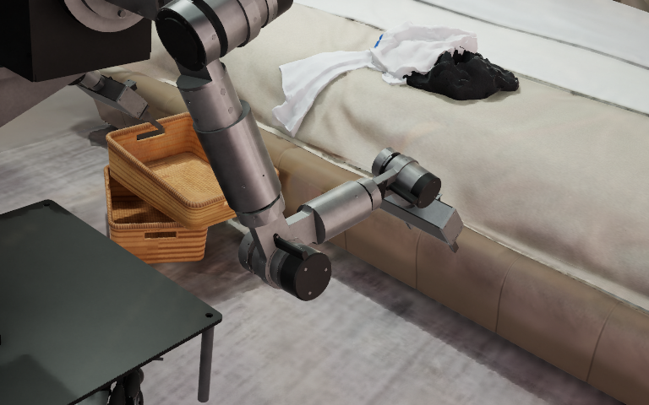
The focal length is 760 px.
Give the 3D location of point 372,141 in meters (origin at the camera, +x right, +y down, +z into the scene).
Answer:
(0.124, -0.159, 1.959)

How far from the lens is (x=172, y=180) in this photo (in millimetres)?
2059

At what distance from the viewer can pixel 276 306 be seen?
1.85 metres

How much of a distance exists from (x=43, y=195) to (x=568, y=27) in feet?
5.83

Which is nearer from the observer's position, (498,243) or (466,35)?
(498,243)

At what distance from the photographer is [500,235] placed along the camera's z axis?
1763 mm

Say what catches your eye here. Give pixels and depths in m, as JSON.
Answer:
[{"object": "white clothes", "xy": [408, 40], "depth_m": 2.041}, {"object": "black clothes", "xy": [457, 69], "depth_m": 1.950}]

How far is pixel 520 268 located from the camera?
167.5cm

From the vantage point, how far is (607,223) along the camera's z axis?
1.64m

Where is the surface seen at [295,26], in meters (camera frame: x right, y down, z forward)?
(-0.088, -0.533, 2.292)

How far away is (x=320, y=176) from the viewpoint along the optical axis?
1.97 metres

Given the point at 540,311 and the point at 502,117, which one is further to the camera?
the point at 502,117

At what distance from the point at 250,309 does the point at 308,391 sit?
0.30 meters

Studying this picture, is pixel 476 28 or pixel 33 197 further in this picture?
pixel 476 28

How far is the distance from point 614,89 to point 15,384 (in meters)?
1.71

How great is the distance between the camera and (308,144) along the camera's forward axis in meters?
2.07

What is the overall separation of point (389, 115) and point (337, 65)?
0.25 metres

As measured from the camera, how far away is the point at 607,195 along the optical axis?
5.456ft
